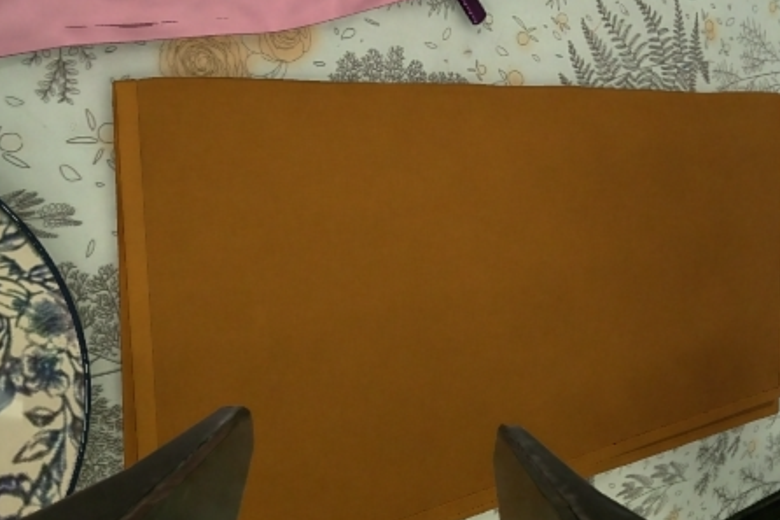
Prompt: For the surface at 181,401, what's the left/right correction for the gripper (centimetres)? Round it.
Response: left by 9

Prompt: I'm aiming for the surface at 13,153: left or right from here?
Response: left

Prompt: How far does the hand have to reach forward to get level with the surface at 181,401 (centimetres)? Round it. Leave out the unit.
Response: 10

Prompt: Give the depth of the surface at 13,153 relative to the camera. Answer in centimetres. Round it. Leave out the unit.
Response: 28

